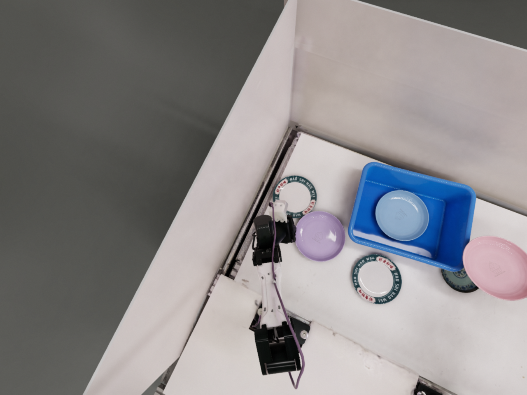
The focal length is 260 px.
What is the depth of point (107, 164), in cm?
204.4
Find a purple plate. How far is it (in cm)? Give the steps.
Position in the image: (322, 240)
Endpoints: (320, 211), (320, 261)
Size in pixels = 261 - 211 = 50 px
True size ≈ 19.8 cm
Depth = focal length · true size / size in pixels = 260 · 19.8 / 50 = 103.0 cm
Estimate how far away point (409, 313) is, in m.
0.959
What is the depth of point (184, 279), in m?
0.674
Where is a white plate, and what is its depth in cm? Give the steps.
Position in the image: (381, 288)
Endpoints: (360, 296), (393, 262)
Size in pixels = √((393 - 360)² + (296 - 262)²) = 47 px
True size ≈ 18.1 cm
Depth = focal length · true size / size in pixels = 260 · 18.1 / 47 = 100.1 cm
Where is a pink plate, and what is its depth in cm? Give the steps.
Position in the image: (482, 254)
Endpoints: (494, 236), (494, 297)
Size in pixels = 297 - 236 = 61 px
True size ≈ 19.7 cm
Depth = focal length · true size / size in pixels = 260 · 19.7 / 61 = 84.0 cm
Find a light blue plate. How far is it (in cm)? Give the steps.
Position in the image: (399, 223)
Endpoints: (375, 215), (428, 215)
Size in pixels = 428 - 375 = 53 px
True size ≈ 19.9 cm
Depth = focal length · true size / size in pixels = 260 · 19.9 / 53 = 97.6 cm
